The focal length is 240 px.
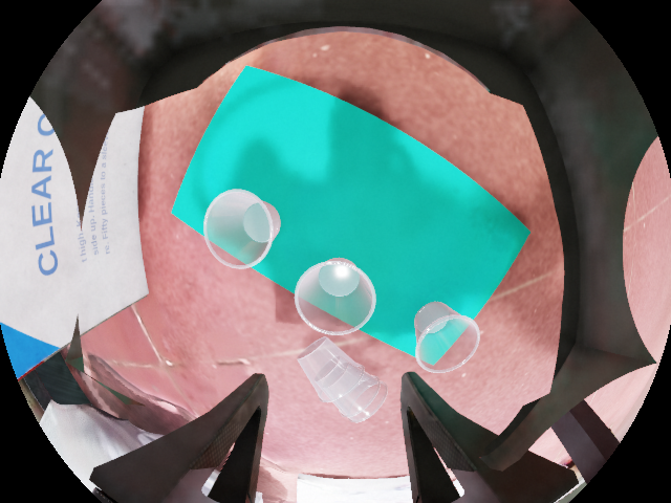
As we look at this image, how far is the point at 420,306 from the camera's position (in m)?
0.151

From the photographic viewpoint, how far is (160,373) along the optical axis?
20.2 centimetres

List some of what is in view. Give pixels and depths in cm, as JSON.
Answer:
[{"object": "clear cup", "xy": [447, 347], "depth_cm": 13.8}]

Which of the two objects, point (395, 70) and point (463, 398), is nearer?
point (395, 70)

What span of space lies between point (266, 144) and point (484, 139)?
148 mm

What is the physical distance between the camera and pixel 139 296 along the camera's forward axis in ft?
0.534

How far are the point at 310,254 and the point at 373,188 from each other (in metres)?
0.057

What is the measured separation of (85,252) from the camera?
0.336ft

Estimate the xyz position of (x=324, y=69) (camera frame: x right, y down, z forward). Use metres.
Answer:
(-0.007, -0.123, 0.127)

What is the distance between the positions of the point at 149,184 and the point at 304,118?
0.473 feet

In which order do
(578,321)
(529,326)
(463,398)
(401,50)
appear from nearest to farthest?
(578,321) < (401,50) < (529,326) < (463,398)

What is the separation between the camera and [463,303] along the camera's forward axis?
14.9 centimetres

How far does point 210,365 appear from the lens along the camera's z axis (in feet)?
0.615

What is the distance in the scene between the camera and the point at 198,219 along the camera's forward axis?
150 millimetres

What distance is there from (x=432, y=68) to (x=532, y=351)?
0.263 m

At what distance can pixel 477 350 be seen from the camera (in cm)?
16.4

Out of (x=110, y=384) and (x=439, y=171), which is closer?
(x=439, y=171)

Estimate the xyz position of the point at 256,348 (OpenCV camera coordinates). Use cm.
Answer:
(-6.5, 8.0, 17.7)
